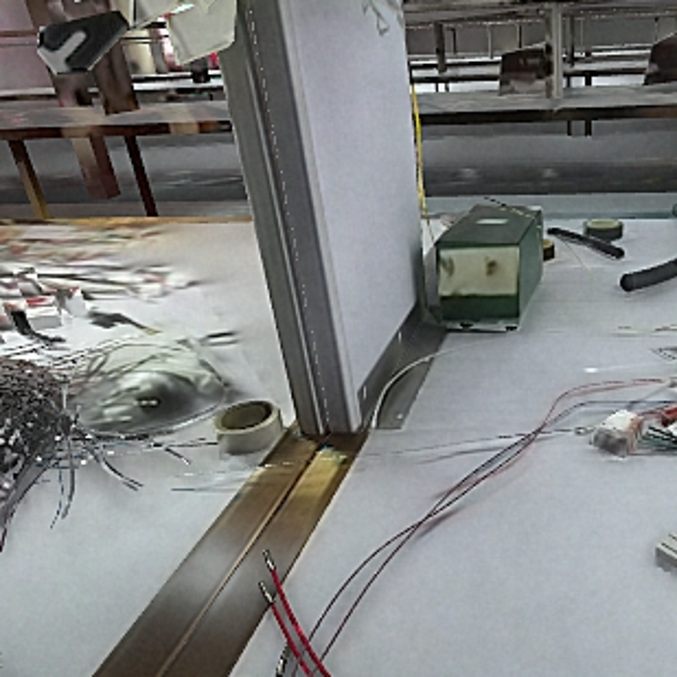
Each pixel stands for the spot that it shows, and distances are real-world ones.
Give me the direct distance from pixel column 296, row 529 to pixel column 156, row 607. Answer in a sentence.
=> The Euclidean distance from pixel column 296, row 529 to pixel column 156, row 607 measures 7.5 cm.
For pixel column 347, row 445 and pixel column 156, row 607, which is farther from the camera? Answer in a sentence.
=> Of pixel column 347, row 445 and pixel column 156, row 607, the one farther from the camera is pixel column 347, row 445.
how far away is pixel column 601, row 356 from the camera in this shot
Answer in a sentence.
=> The distance from the camera to pixel column 601, row 356 is 49.7 cm.
